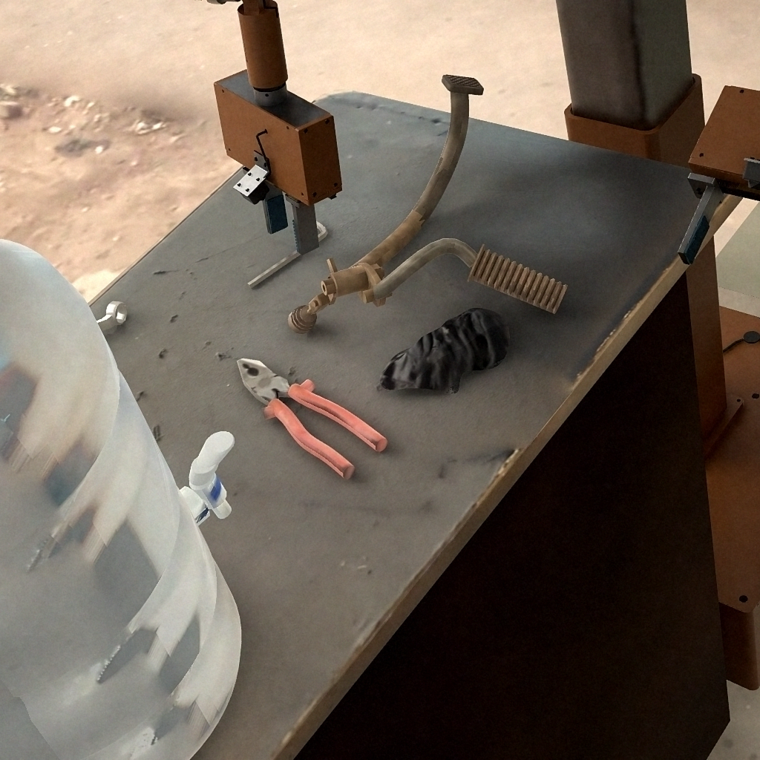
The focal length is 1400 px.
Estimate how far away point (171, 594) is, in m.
1.032
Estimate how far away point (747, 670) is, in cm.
211.2
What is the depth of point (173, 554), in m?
1.045
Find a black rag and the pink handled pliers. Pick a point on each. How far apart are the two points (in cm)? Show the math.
Black rag: pixel (423, 365), depth ≈ 135.5 cm
Pink handled pliers: pixel (269, 387), depth ≈ 139.5 cm
Difference across the image ≈ 15.3 cm
Depth difference = 139.5 − 135.5 = 4.0 cm
Straight-line distance = √(difference across the image² + depth difference²) = √(15.3² + 4.0²) = 15.8 cm
